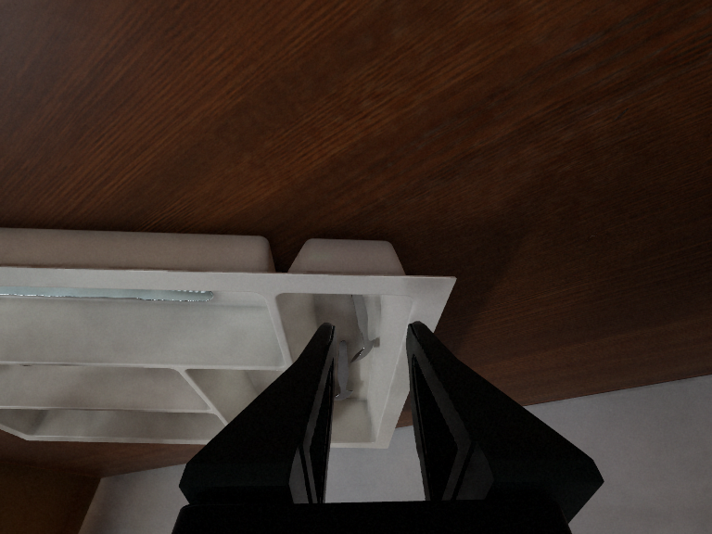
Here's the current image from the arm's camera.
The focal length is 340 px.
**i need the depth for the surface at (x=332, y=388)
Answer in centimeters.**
approx. 12.9 cm

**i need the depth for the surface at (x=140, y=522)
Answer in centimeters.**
approx. 72.8 cm

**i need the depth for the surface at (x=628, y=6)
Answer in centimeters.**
approx. 12.5 cm

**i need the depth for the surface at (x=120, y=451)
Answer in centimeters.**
approx. 67.4 cm

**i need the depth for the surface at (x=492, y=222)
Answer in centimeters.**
approx. 20.5 cm

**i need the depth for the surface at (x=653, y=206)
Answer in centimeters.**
approx. 19.4 cm

